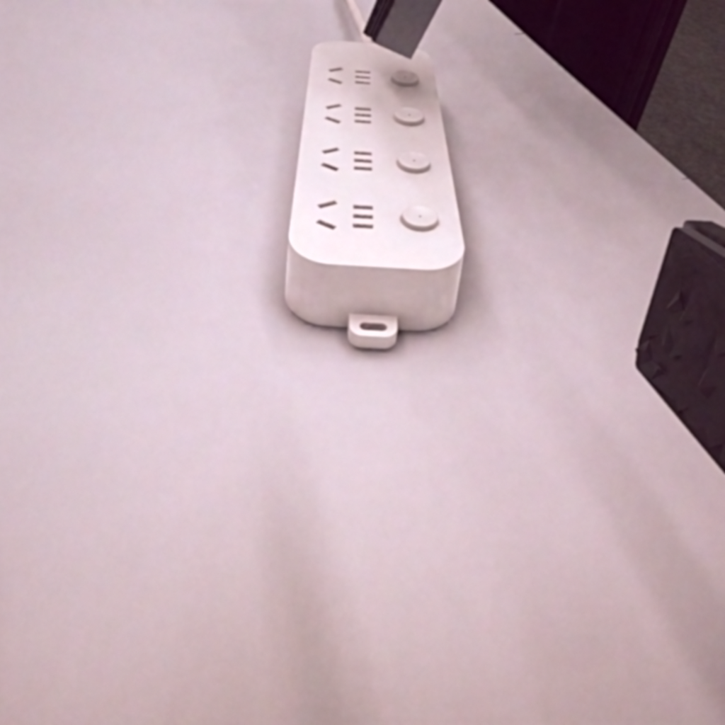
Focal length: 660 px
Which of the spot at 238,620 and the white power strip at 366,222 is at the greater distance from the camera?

The white power strip at 366,222

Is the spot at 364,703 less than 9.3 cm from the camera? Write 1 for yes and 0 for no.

0

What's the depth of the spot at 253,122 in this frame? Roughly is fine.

37 cm

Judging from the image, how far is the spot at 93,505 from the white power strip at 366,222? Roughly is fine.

14 cm

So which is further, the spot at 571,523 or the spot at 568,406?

The spot at 568,406

